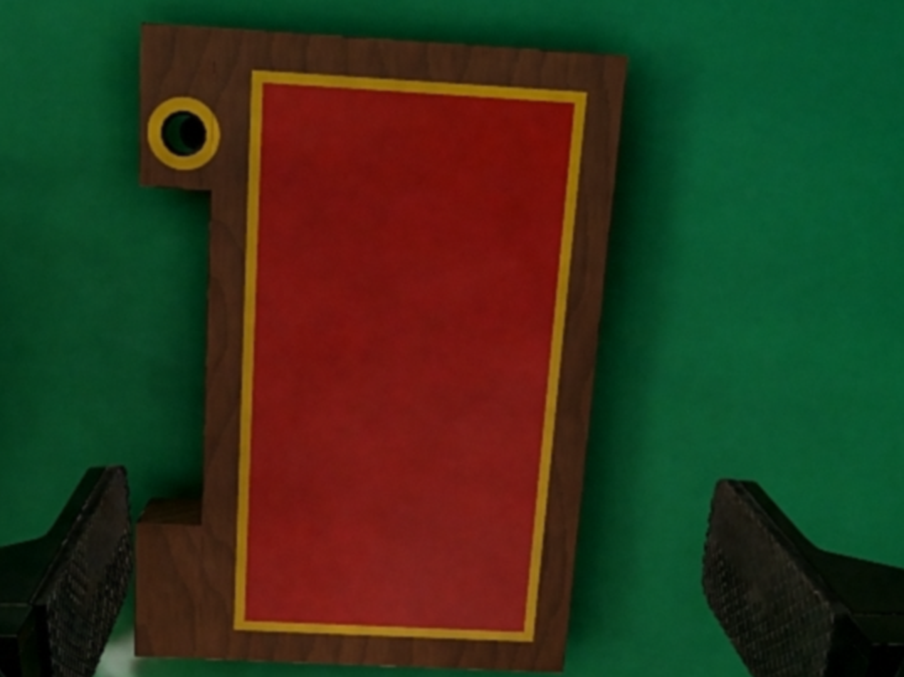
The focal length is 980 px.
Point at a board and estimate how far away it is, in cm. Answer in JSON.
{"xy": [457, 333], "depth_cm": 18.8}
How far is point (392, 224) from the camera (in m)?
0.183
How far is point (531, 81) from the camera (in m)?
0.179
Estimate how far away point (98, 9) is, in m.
0.187
